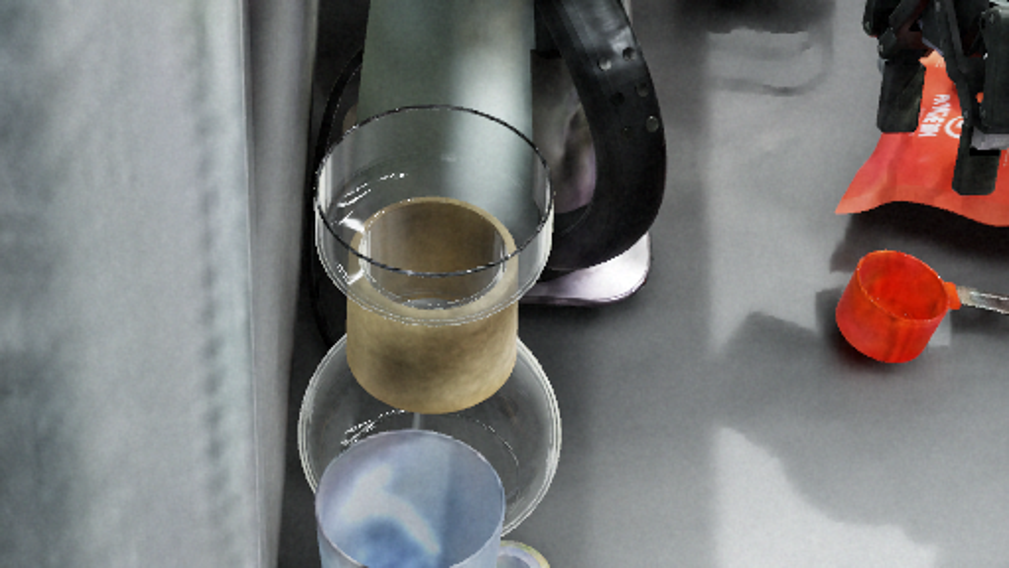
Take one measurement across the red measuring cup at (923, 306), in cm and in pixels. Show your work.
Actual span: about 5.2 cm
Edge pixels: (901, 362), (937, 274)
Span in the image = sqrt((937 - 901)^2 + (362 - 274)^2) = 95 px
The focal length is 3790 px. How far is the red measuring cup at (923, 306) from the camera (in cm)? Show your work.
Depth = focal length * actual span / span in the image = 3790 * 5.2 / 95 = 207.5 cm
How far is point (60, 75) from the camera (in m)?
1.466
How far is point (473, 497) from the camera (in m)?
1.807
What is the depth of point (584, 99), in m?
1.859
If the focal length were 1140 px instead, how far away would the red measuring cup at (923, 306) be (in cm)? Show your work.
Depth = focal length * actual span / span in the image = 1140 * 5.2 / 95 = 62.4 cm
